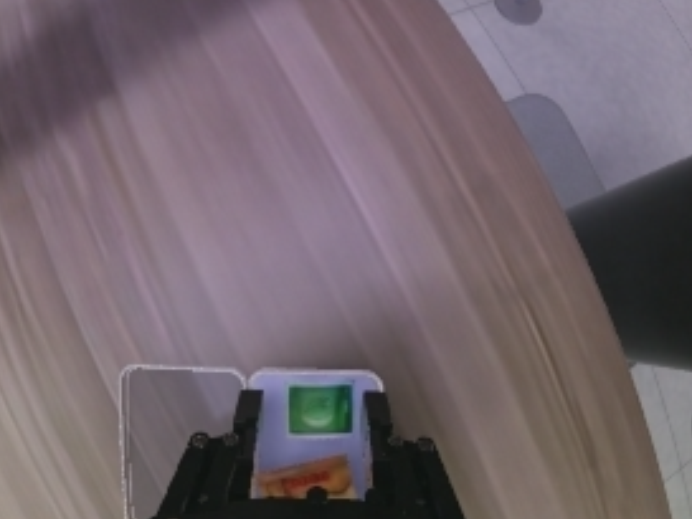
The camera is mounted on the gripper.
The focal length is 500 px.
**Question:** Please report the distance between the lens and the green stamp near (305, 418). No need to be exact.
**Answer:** 20 cm

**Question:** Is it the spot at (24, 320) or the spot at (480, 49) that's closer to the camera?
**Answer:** The spot at (24, 320)

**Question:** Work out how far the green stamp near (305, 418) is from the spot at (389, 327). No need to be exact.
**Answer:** 5 cm

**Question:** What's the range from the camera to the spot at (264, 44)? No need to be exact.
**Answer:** 23 cm

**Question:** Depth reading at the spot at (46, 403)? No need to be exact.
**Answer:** 20 cm

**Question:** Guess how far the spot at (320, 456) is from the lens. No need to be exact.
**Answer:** 20 cm

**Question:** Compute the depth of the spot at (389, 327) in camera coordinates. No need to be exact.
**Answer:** 22 cm

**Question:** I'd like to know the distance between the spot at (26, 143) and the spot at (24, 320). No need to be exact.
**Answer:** 9 cm

